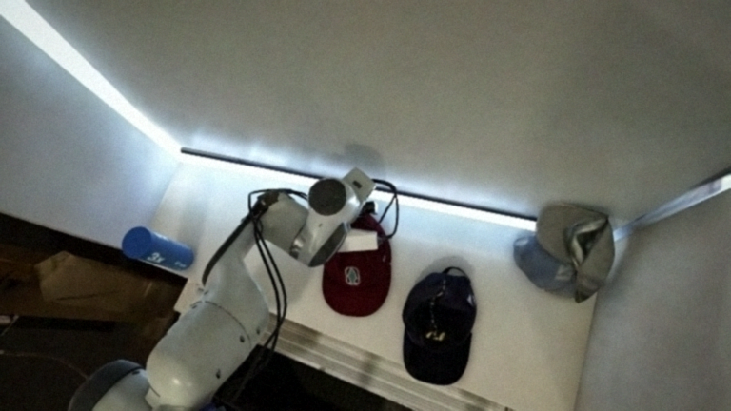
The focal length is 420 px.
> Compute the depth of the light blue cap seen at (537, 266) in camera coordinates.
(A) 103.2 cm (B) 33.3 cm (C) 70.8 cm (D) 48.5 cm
(A)
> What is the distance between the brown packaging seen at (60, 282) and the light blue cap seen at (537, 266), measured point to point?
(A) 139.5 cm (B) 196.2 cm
(A)
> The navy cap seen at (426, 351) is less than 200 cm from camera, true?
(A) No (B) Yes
(B)
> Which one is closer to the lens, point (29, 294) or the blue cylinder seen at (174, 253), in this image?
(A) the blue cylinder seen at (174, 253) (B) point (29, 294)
(A)
